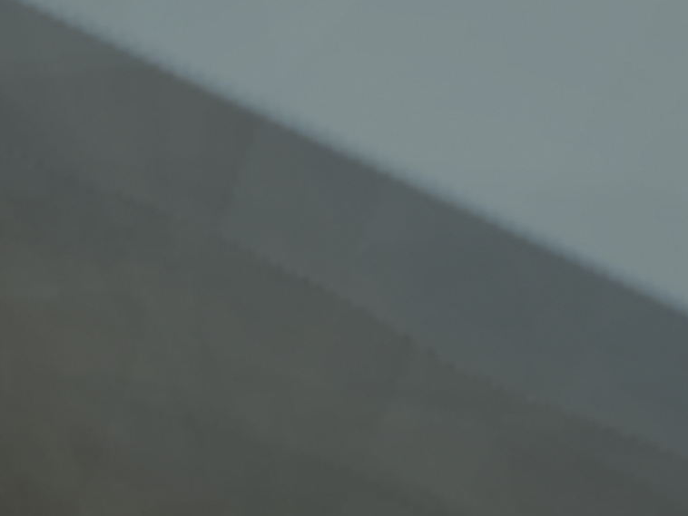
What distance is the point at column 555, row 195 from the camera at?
Somewhere near 0.104 meters.

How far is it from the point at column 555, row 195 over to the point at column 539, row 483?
0.043 meters

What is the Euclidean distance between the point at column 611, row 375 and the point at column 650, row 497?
0.021 meters

